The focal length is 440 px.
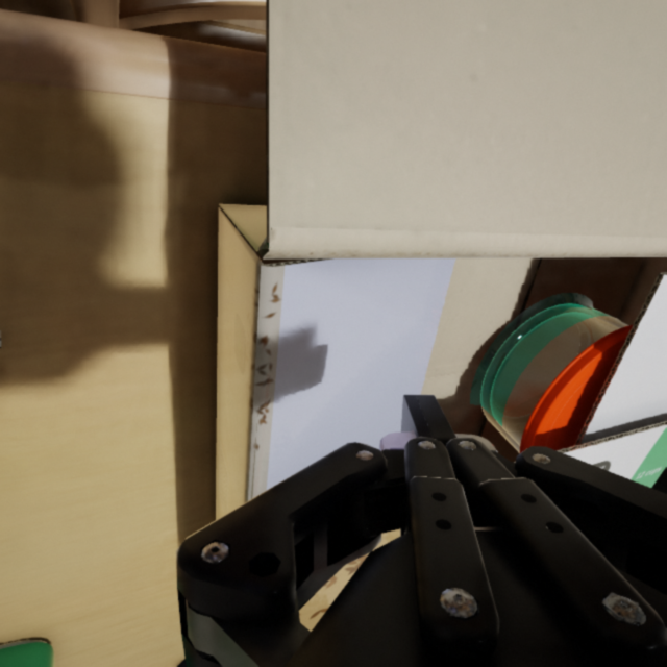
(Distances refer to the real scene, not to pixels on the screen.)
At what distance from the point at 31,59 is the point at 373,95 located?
0.469 ft

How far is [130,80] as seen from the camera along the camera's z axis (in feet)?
0.65

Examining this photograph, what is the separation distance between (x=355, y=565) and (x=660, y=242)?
26.5 cm

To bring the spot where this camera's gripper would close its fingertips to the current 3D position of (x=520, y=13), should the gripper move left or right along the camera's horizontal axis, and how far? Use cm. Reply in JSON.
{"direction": "right", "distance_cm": 4.5}

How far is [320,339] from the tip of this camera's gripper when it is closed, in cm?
6.0

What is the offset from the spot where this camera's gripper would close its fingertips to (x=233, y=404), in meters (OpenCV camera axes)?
(-0.086, 0.006, 0.066)

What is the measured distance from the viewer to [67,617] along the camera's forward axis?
1.115 ft

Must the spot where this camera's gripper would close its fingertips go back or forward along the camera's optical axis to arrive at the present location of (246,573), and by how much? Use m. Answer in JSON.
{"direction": "back", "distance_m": 0.092}

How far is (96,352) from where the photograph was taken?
0.25 meters

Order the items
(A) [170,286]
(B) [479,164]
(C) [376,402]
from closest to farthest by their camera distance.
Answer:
(B) [479,164], (A) [170,286], (C) [376,402]

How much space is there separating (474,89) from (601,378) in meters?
0.25

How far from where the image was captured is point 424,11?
165mm

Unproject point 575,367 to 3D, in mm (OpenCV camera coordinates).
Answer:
(176, 25, 320)

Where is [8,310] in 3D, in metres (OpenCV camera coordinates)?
(-0.164, -0.012, 0.222)

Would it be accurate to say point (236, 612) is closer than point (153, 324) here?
Yes

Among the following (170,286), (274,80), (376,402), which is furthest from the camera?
(376,402)

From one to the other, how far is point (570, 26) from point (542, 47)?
0.02 metres

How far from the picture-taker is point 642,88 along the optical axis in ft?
0.72

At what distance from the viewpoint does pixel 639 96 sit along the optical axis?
0.22 meters

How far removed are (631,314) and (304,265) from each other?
391 millimetres

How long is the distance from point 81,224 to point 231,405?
0.12 m

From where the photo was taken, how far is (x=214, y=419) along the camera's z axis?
307mm

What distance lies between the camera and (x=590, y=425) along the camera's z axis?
333 mm

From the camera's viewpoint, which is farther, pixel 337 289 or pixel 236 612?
pixel 337 289

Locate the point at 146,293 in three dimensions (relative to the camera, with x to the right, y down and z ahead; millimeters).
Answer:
(-105, -22, 246)

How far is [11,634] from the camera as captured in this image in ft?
1.07

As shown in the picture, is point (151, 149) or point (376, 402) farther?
point (376, 402)
